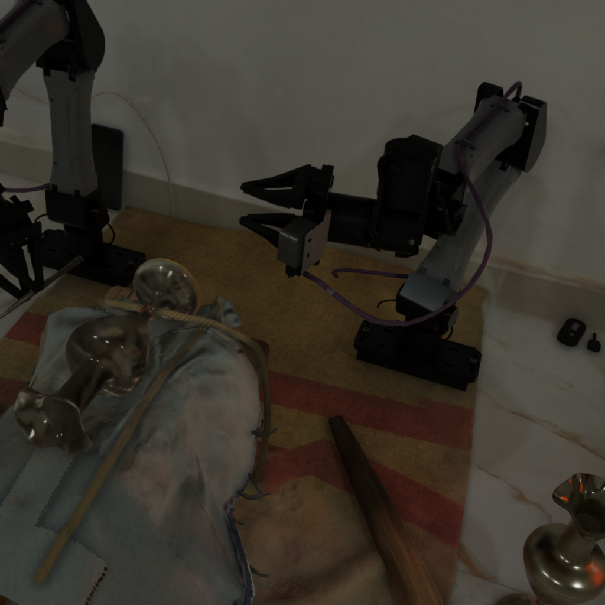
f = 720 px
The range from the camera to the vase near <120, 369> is 705mm.
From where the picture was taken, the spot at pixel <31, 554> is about 603mm away.
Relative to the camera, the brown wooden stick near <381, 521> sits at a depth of 913mm.
